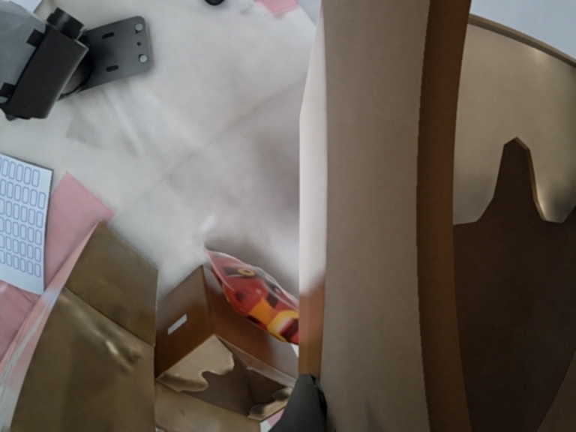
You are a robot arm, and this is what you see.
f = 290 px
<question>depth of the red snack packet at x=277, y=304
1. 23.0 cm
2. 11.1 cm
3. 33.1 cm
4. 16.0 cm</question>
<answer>3.</answer>
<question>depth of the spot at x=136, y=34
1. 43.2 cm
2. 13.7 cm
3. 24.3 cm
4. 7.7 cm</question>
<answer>3.</answer>
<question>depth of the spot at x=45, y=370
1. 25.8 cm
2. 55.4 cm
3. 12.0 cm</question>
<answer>3.</answer>
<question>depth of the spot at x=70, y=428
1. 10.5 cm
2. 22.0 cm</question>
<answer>1.</answer>
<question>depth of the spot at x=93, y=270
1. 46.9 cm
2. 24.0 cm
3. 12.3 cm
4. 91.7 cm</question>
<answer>2.</answer>
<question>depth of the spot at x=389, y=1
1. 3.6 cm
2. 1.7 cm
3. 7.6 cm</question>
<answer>2.</answer>
